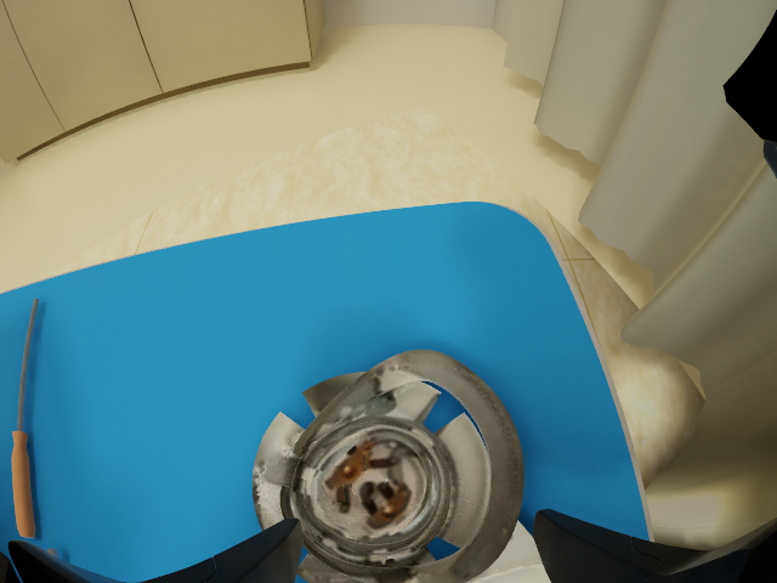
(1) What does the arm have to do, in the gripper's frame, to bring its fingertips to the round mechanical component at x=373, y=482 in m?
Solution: left: 0.015 m, then up: 0.005 m, then forward: 0.029 m
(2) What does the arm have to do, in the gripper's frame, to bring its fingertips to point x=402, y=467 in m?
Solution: left: 0.004 m, then up: 0.009 m, then forward: 0.034 m
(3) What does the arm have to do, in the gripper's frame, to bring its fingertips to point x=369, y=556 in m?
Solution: left: 0.017 m, then down: 0.020 m, then forward: 0.015 m
